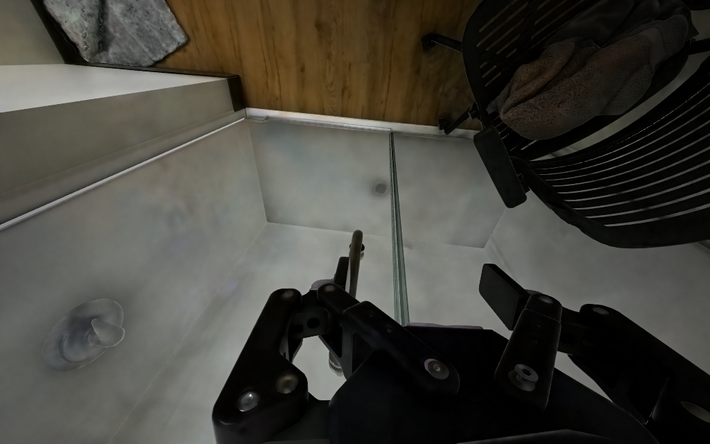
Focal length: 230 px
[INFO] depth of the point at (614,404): 6 cm
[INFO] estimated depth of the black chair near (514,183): 58 cm
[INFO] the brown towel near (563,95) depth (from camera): 53 cm
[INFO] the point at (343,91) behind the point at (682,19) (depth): 65 cm
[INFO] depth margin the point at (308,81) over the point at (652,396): 105 cm
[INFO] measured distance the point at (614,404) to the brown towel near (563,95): 70 cm
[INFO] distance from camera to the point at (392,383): 7 cm
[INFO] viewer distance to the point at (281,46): 106 cm
